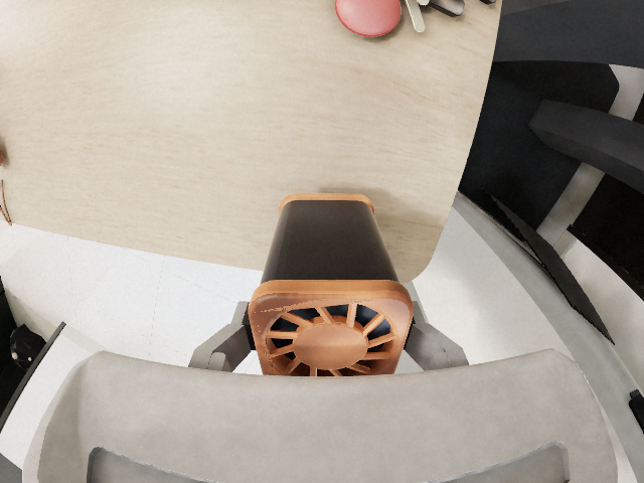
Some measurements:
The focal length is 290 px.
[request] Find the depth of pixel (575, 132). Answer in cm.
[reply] 61.5
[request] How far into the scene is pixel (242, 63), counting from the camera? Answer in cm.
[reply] 15.9
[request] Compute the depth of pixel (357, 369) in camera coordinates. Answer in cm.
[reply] 10.9
